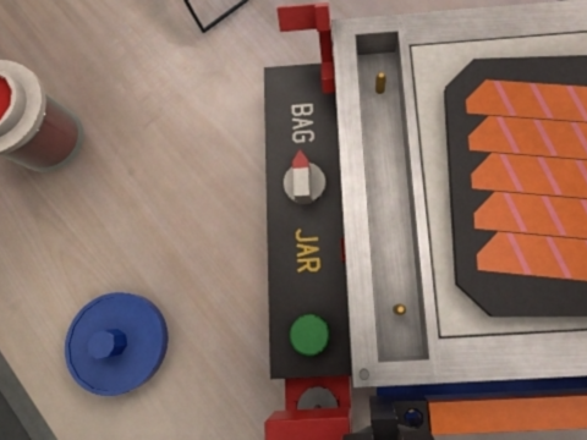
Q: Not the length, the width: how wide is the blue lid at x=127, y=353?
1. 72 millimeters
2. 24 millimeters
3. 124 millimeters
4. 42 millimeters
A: 1.
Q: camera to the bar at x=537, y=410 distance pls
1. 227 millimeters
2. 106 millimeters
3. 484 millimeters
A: 1.
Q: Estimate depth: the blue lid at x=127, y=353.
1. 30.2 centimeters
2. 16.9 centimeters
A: 1.
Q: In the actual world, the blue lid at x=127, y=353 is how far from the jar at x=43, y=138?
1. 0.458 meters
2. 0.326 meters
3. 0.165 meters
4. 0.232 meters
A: 3.
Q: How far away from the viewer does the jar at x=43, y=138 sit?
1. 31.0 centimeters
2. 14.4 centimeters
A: 1.
